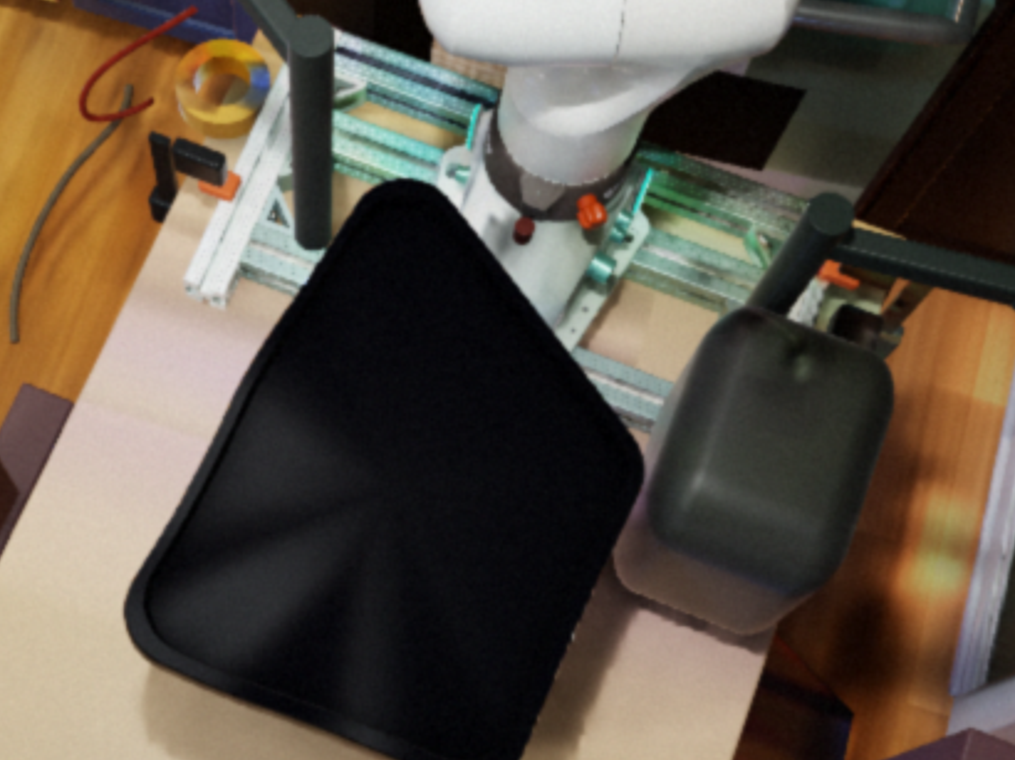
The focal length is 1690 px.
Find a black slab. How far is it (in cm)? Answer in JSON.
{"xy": [434, 493], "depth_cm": 117.2}
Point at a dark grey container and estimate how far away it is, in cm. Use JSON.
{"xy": [800, 469], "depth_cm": 118.6}
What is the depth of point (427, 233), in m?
1.236
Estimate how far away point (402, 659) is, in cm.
112.2
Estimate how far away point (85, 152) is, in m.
2.348
